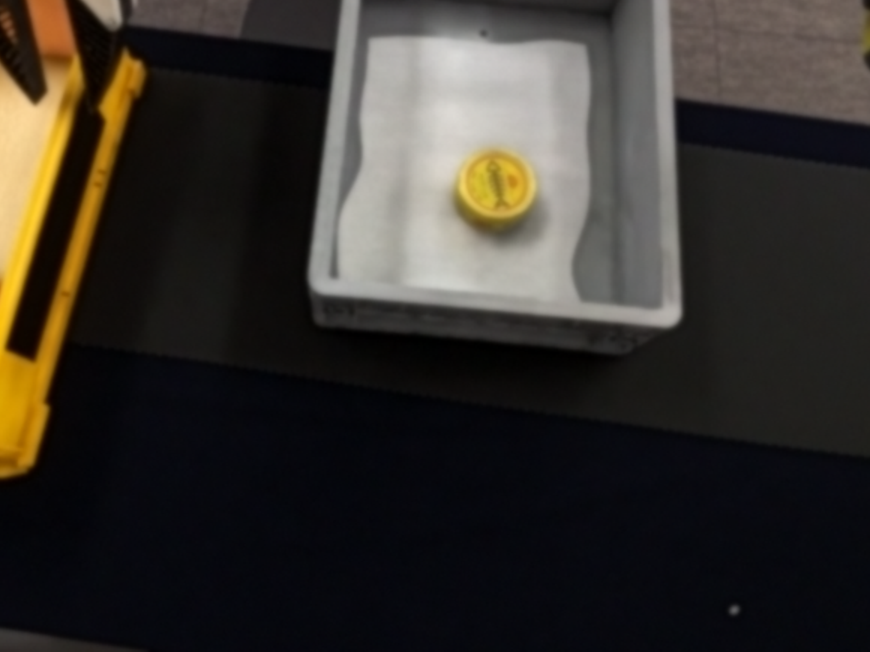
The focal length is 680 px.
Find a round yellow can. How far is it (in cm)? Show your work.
Location: (479, 188)
Endpoints: (475, 227), (512, 152)
Apparent size = √((512 - 475)² + (227 - 152)²) = 84 px
Real size ≈ 7.9 cm
Distance from the camera = focal length × real size / apparent size = 680 × 7.9 / 84 = 64.0 cm
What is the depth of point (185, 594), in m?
0.58
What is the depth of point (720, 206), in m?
0.69
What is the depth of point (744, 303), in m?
0.66
